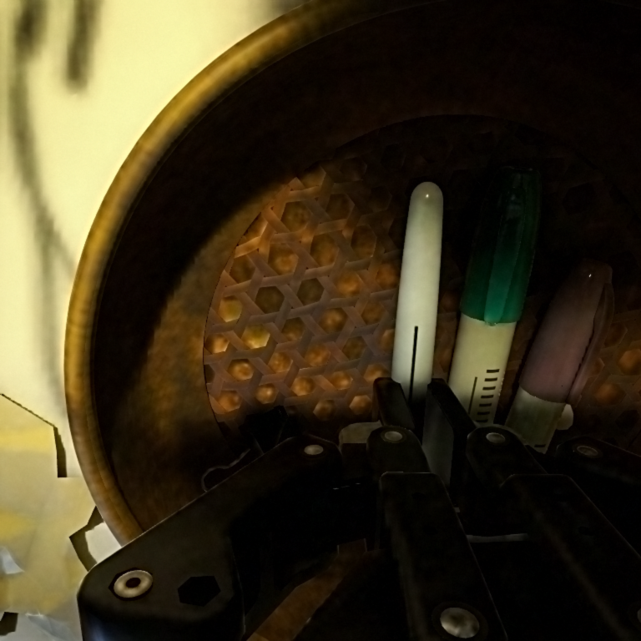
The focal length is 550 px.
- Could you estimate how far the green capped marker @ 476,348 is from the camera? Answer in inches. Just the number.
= 7.7
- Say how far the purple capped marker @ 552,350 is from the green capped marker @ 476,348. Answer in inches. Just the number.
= 1.0
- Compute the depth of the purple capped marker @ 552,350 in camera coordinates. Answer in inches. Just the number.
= 7.6
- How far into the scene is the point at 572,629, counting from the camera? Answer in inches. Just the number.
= 3.0
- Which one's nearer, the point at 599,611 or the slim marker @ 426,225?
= point at 599,611
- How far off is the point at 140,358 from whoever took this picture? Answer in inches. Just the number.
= 7.7
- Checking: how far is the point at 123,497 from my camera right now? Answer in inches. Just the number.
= 7.2
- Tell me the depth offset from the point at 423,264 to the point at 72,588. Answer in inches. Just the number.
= 3.9
